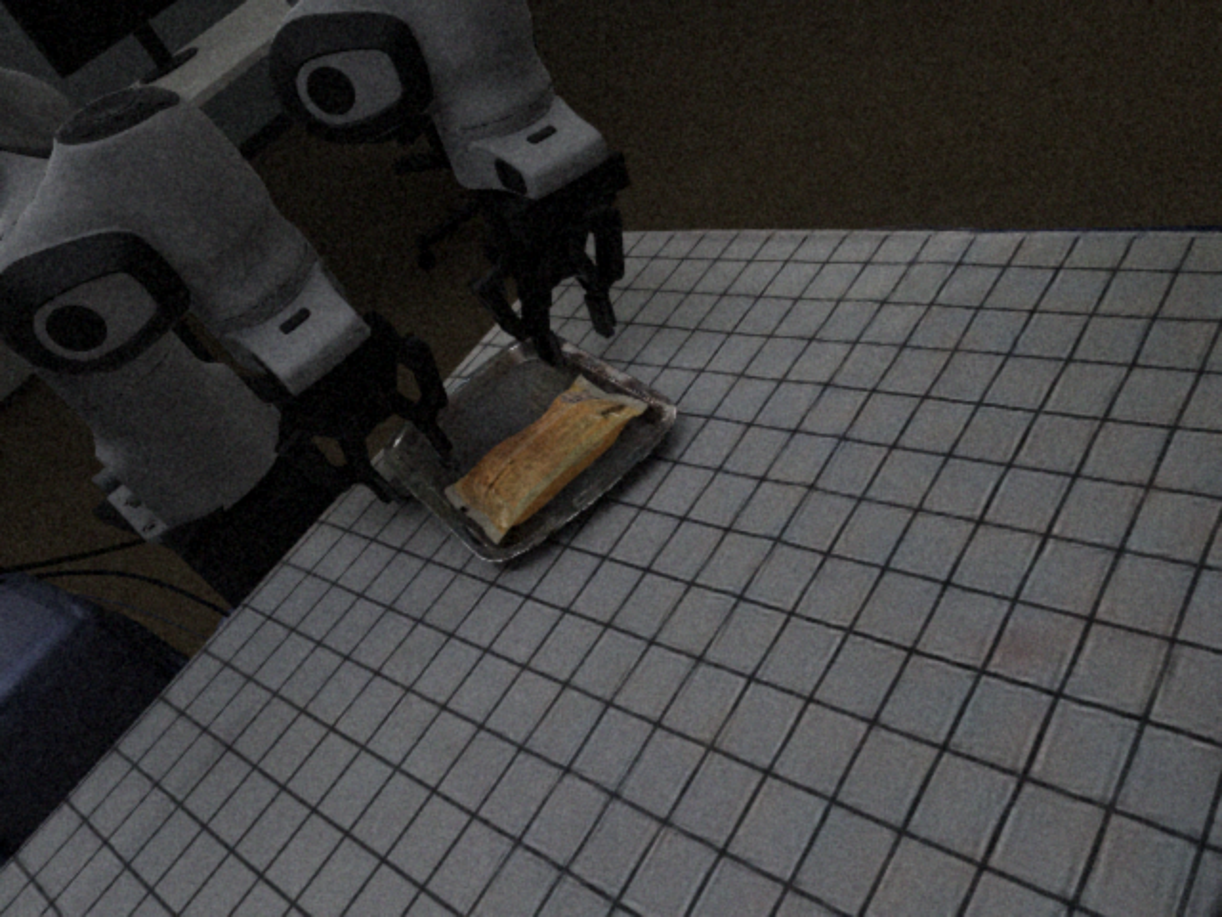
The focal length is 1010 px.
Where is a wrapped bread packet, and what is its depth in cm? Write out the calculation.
Pixel: (518, 478)
Endpoints: (470, 517), (616, 393)
Span in the image = sqrt((616 - 470)^2 + (517 - 393)^2) = 192 px
Real span ≈ 14.9 cm
Depth = focal length * real span / span in the image = 1010 * 14.9 / 192 = 78.4 cm
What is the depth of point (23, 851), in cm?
73.7
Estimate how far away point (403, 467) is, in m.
0.860
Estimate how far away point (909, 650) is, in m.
0.548
